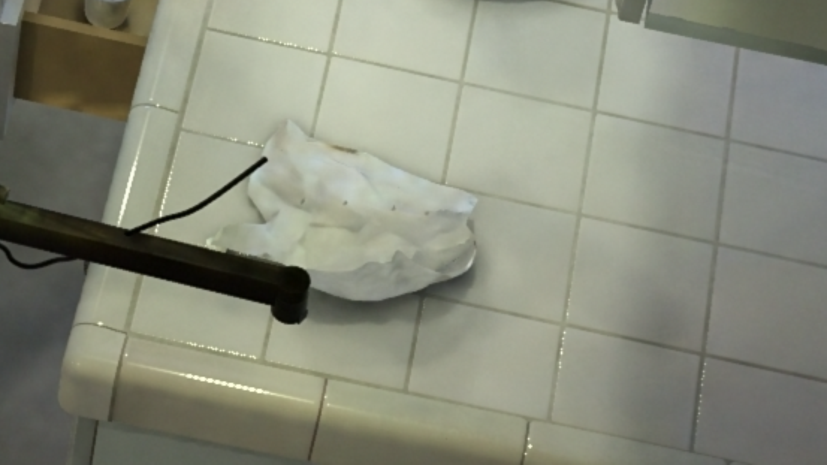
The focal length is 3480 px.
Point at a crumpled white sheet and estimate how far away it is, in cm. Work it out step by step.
Position in the image: (364, 205)
Edges: (248, 183), (464, 272)
Apparent size = sqrt((464 - 248)**2 + (272 - 183)**2) = 234 px
Actual size ~ 18.6 cm
Distance = focal length * actual size / apparent size = 3480 * 18.6 / 234 = 276.6 cm
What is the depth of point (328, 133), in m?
2.800
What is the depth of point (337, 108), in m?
2.819
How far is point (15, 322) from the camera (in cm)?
377.5
